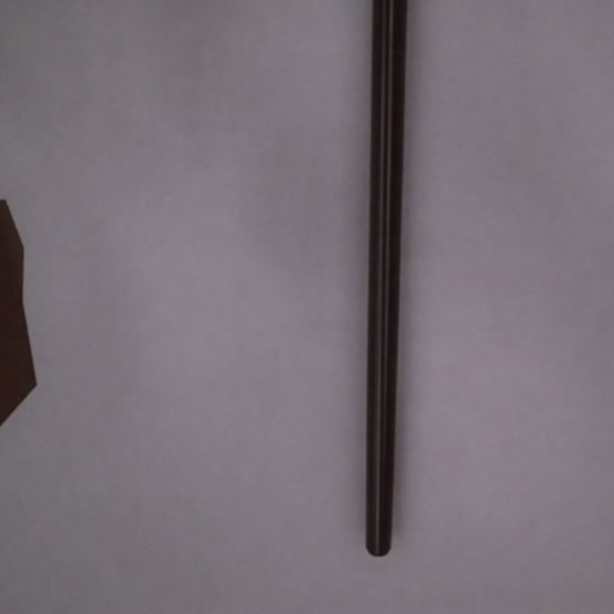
Query: What is the depth gap between the gripper fingertips and the point at x=374, y=281, along the approach direction only?
a. 5 mm
b. 9 mm
c. 19 mm
d. 40 mm
Result: d
